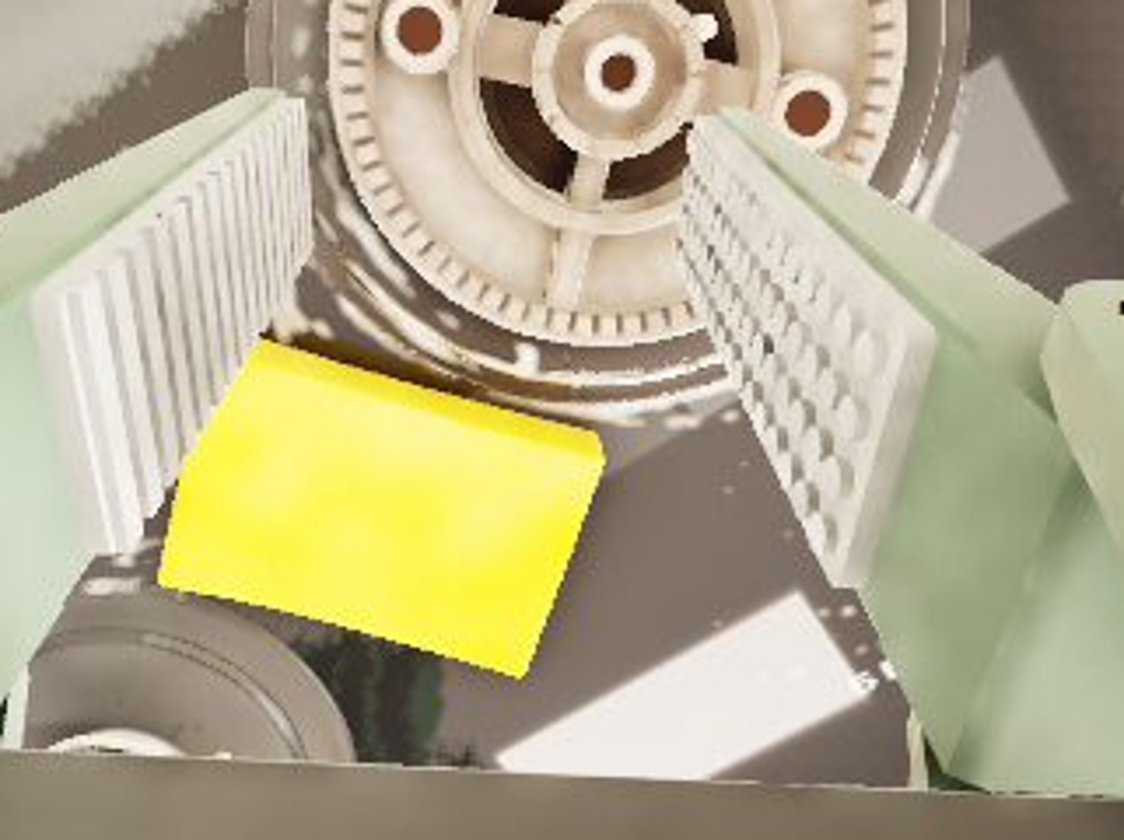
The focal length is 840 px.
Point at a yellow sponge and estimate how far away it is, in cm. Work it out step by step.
Pixel: (383, 484)
Endpoints: (347, 625), (414, 385)
Apparent size = √((414 − 347)² + (625 − 385)²) = 249 px
Actual size ≈ 7.9 cm
Distance from the camera = focal length × actual size / apparent size = 840 × 7.9 / 249 = 26.7 cm
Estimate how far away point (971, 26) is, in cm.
22.5
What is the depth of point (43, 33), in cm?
23.0
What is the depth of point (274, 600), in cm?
25.8
